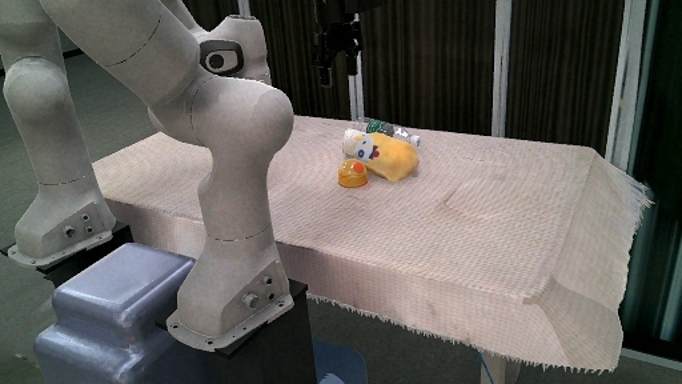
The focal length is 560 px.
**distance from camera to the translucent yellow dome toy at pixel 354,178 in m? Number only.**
1.34

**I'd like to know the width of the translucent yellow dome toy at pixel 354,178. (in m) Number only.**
0.07

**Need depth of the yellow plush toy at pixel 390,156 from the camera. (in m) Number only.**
1.36

